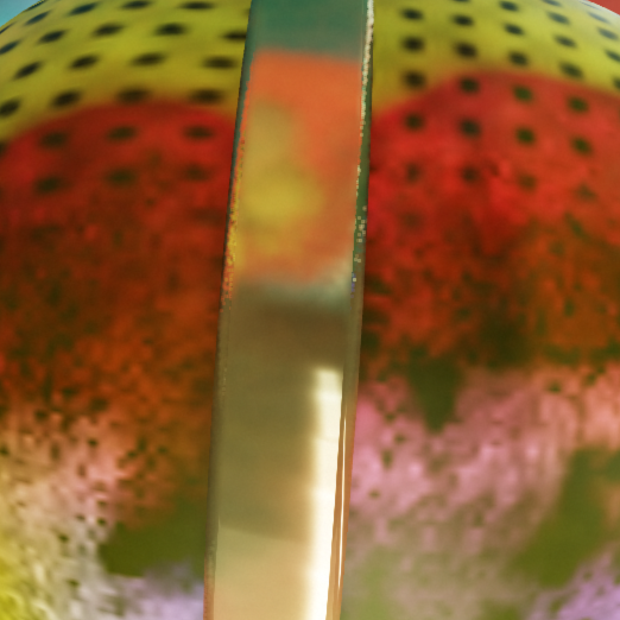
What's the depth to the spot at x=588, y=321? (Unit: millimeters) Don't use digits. Forty-seven millimetres.
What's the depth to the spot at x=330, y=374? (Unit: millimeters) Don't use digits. Forty-five millimetres.
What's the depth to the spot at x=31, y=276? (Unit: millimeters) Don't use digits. Forty-eight millimetres.
